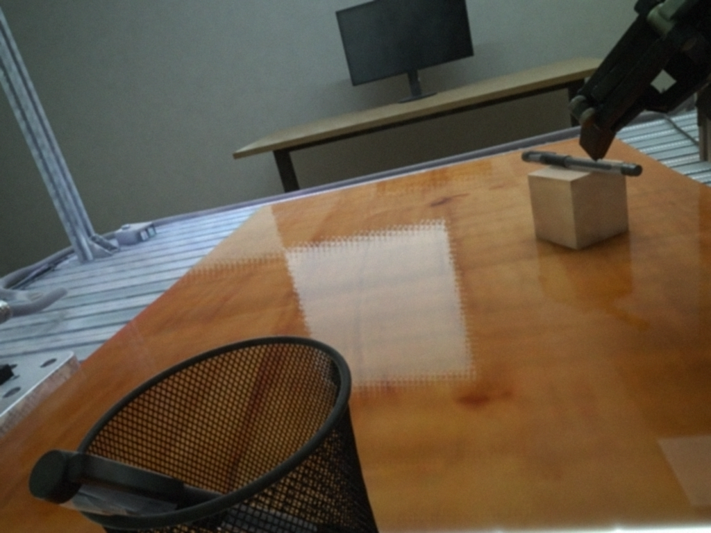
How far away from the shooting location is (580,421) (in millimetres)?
272

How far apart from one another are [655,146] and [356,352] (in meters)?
0.569

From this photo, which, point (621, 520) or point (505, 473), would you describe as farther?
point (505, 473)

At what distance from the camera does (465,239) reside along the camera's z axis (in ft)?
1.840

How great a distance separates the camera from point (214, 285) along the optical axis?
62.2cm

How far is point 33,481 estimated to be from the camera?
0.123 metres

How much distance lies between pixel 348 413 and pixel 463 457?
4.79 inches

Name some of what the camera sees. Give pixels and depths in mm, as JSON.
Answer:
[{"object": "light wooden block", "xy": [579, 216], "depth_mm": 457}, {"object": "black pen holder", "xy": [113, 523], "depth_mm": 135}]

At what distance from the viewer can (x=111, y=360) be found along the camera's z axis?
1.611ft

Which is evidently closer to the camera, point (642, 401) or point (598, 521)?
point (598, 521)

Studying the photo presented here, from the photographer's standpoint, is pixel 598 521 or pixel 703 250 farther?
pixel 703 250

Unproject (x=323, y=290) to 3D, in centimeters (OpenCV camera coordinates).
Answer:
(-3.2, 2.4, 52.4)

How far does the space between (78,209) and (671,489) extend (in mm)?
938

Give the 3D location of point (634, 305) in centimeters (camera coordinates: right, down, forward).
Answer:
(19.1, 2.6, 36.2)

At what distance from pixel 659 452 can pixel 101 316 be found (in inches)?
22.87

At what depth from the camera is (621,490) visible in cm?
22.8

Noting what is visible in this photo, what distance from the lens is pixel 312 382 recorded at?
208 mm

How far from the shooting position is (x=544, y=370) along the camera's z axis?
319 mm
